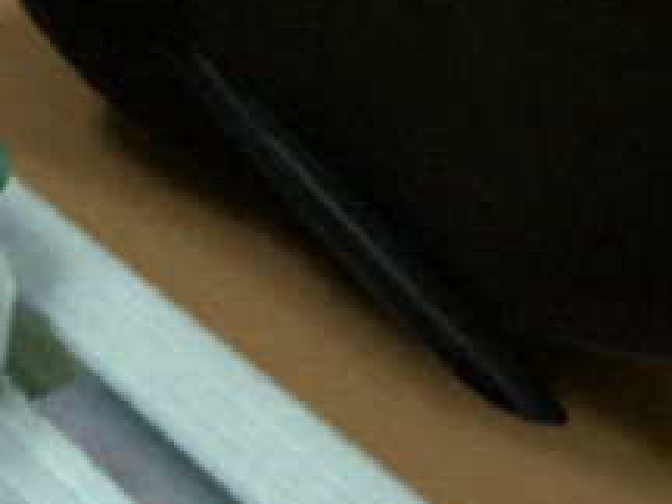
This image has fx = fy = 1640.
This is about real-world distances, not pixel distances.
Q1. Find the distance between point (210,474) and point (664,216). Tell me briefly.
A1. Straight-line distance, point (210,474) to point (664,216): 65mm.

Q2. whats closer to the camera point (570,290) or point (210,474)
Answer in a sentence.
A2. Comparing point (570,290) and point (210,474), the smaller distance from the camera belongs to point (210,474).

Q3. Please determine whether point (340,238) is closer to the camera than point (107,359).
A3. no

